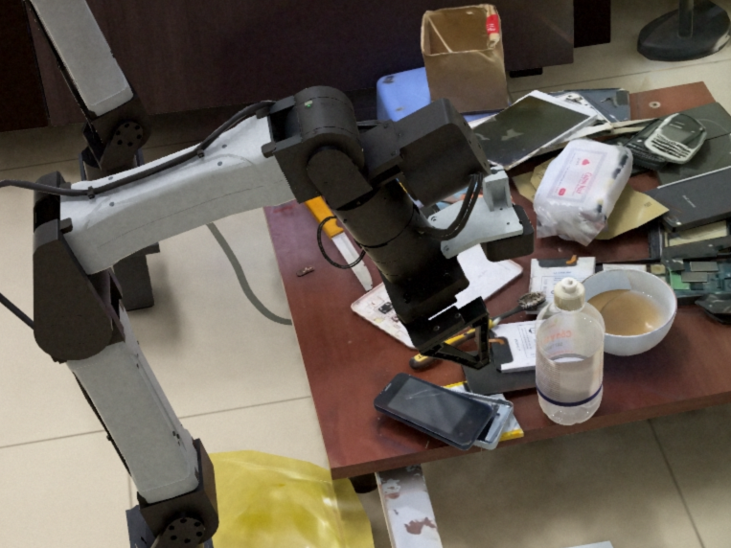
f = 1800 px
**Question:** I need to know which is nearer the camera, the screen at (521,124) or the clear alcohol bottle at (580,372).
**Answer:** The clear alcohol bottle

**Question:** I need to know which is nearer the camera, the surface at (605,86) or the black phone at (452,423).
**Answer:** The black phone at (452,423)

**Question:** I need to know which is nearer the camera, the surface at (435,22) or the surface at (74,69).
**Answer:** The surface at (74,69)

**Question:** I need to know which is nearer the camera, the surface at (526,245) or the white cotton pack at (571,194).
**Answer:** The surface at (526,245)

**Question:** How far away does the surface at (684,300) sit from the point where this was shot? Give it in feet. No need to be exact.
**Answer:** 6 feet

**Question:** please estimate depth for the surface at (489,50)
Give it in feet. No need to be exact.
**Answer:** 7 feet

